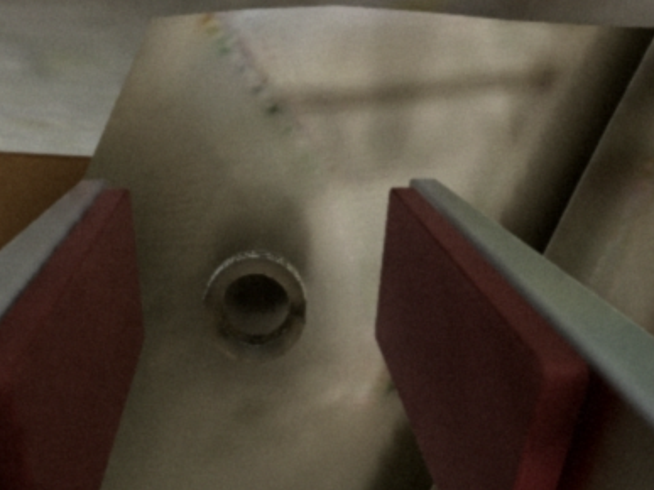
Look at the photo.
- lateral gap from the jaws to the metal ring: 0.8 centimeters left.
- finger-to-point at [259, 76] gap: 4.6 centimeters.
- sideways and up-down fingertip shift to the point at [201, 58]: 1.0 centimeters left, then 2.4 centimeters up.
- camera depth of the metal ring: 9.3 centimeters.
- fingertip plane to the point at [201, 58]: 4.2 centimeters.
